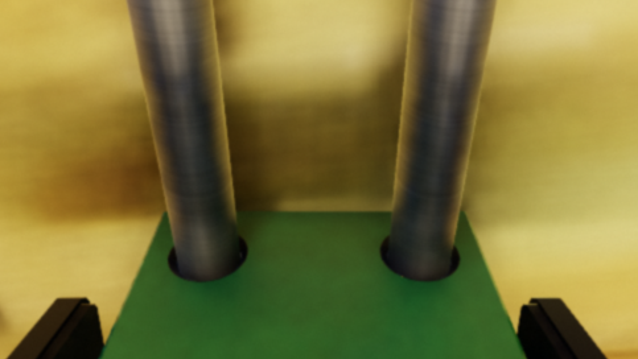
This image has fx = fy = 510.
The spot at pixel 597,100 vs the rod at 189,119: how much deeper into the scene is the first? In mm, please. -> 23mm
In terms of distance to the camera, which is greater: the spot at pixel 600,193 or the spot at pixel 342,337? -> the spot at pixel 600,193
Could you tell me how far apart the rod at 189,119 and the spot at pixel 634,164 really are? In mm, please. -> 105mm
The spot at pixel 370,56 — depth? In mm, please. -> 108mm
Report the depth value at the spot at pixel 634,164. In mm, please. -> 122mm
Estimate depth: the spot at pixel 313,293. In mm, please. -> 105mm
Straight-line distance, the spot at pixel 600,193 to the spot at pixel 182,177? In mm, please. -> 102mm
